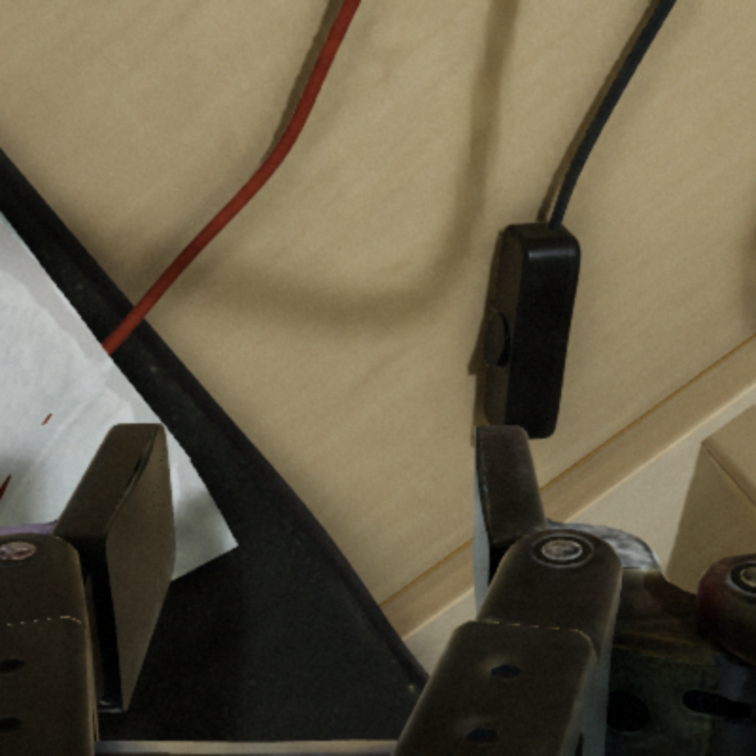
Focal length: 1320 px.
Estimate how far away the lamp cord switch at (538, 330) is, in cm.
35.4
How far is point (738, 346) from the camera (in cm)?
38.1
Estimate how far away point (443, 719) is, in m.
0.099
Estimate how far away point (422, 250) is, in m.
0.338
